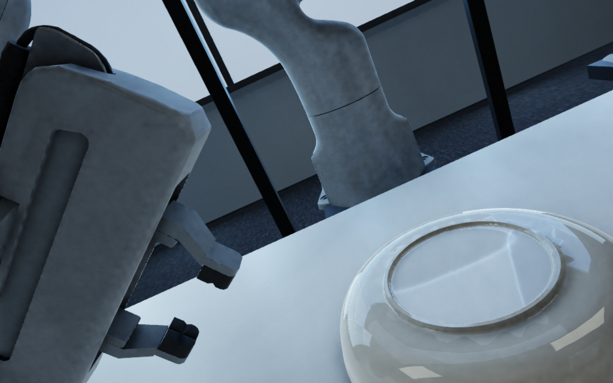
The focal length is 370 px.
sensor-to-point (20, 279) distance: 18.6 centimetres
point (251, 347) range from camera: 29.1 centimetres
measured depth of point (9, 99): 16.6 centimetres
